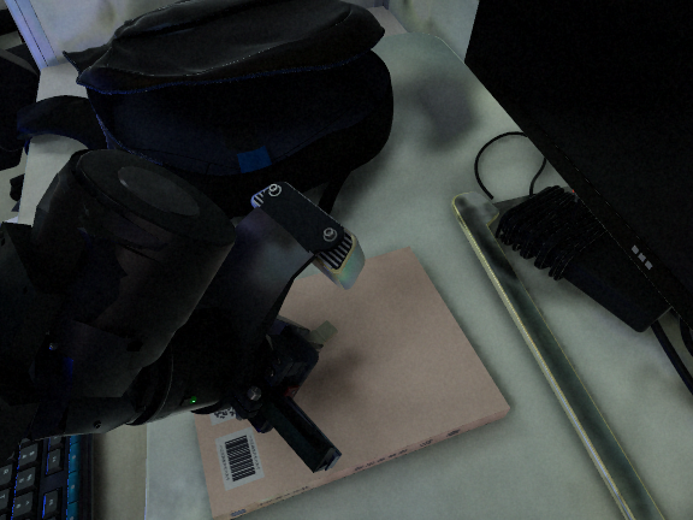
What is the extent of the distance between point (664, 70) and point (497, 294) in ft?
0.654

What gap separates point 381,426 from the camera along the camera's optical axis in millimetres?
337

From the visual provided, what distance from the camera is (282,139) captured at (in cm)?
54.2

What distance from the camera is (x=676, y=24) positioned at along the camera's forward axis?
0.283 metres

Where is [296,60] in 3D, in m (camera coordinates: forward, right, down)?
(0.430, -0.045, -0.176)

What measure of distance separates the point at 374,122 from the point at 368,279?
0.609ft

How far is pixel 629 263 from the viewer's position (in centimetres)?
40.6

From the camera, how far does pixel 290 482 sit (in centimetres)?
31.3

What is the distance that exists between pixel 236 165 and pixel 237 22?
154mm

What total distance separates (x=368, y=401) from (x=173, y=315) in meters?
0.209

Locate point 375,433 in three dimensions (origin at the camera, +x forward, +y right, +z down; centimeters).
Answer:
(33.4, 1.9, 11.8)

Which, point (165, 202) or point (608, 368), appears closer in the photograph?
point (165, 202)

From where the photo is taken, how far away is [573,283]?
0.419 metres

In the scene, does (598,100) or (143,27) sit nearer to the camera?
(598,100)

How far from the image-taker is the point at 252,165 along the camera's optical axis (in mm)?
504

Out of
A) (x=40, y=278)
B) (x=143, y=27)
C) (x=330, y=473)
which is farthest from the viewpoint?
(x=143, y=27)

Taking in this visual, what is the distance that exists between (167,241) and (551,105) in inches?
13.46

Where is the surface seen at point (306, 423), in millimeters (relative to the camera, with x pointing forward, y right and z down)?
(251, -21, 84)

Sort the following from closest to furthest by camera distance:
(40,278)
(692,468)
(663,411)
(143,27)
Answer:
(40,278) < (692,468) < (663,411) < (143,27)

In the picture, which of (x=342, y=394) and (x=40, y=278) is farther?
(x=342, y=394)

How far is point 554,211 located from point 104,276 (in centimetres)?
38.6

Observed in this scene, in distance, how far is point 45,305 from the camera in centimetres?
14.5

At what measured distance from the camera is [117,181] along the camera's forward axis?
157 millimetres
